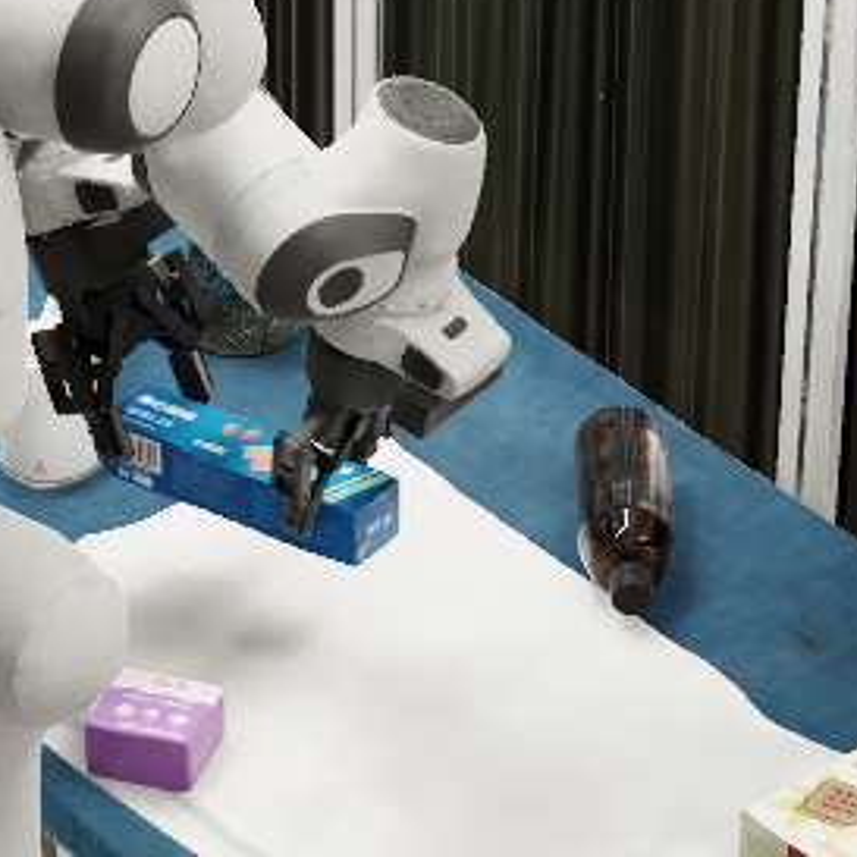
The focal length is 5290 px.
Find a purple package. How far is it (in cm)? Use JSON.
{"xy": [189, 726], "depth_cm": 339.2}
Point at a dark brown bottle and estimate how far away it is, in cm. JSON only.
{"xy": [604, 478], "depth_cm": 361.0}
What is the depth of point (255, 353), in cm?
385.6
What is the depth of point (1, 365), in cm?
290.0
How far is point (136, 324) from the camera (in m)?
3.498
